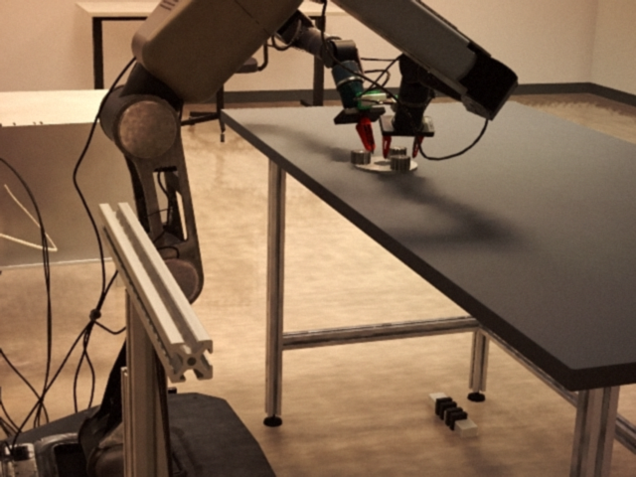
depth of the spot at pixel 159,419 (feet)	4
the spot at pixel 31,356 vs the silver carrier plate located at 366,168 depth delta (feet)	4
Euclidean the spot at pixel 106,394–the silver carrier plate located at 366,168 (feet)	2
